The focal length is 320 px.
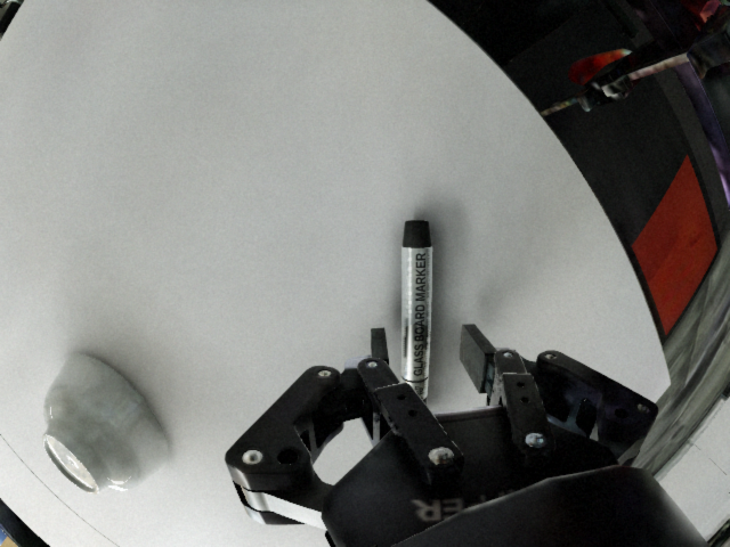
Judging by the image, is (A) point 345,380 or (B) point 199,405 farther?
(B) point 199,405

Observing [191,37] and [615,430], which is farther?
[191,37]

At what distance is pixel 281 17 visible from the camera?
0.426 feet

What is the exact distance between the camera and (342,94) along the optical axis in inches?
5.63

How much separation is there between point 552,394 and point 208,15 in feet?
0.875

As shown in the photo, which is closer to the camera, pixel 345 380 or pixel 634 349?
pixel 345 380

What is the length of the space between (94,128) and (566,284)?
32.1 centimetres

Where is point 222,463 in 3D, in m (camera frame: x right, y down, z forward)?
(-0.111, 0.148, 0.200)

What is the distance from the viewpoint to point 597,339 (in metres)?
0.182

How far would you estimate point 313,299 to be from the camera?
0.169 m

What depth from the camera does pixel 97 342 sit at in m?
0.173

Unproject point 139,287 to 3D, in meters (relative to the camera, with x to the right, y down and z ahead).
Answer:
(-0.141, 0.009, 0.164)

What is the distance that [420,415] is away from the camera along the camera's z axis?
8.1 centimetres

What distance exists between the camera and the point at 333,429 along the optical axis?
11.3 cm

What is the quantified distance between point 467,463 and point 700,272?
1.904 metres

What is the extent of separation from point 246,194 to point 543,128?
169 mm

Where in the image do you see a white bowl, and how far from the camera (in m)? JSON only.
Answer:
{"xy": [81, 429], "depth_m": 0.136}

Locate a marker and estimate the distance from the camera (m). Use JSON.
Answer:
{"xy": [412, 300], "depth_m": 0.153}

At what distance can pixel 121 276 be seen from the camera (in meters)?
0.162
